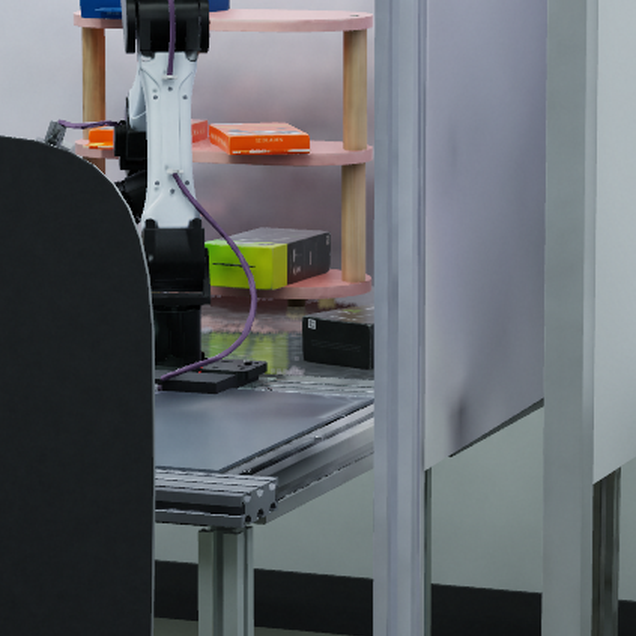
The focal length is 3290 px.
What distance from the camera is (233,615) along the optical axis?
301.0 cm

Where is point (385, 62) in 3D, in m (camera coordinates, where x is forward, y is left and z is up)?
(3.149, -0.065, 0.244)

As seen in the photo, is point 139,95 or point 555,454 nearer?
point 555,454

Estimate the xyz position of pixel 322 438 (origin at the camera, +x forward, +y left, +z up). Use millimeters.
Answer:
(3226, -4, -118)

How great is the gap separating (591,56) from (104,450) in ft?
2.427

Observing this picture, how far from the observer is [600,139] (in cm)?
326.2

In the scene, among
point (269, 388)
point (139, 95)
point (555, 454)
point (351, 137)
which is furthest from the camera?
point (351, 137)

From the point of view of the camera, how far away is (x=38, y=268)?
2.607m

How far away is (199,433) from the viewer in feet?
10.604

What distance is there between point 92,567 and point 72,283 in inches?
8.86

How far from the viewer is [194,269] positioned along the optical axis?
3.548 m

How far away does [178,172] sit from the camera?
355.2cm

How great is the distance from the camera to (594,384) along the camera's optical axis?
10.783ft

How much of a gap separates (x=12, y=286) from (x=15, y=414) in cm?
10.1

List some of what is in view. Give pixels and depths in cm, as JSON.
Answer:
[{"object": "orange shaving razor pack", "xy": [268, 143], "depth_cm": 404.5}]

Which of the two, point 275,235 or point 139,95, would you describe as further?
point 275,235

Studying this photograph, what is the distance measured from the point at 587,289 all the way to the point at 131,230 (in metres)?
0.657

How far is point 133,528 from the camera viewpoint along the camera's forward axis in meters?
2.603
